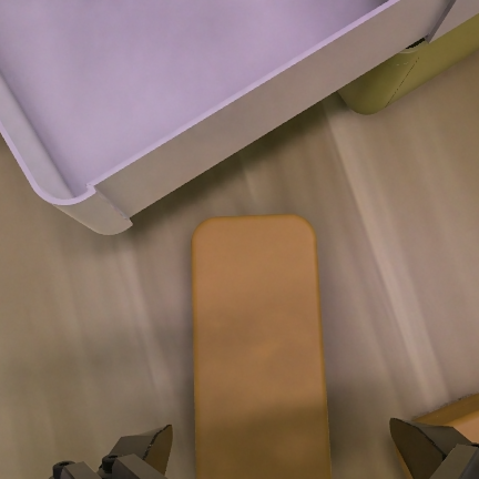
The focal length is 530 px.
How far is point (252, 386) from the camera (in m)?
0.263
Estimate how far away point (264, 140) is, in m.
0.320
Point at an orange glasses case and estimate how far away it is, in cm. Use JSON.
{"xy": [269, 309], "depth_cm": 26.9}
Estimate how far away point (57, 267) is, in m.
0.311
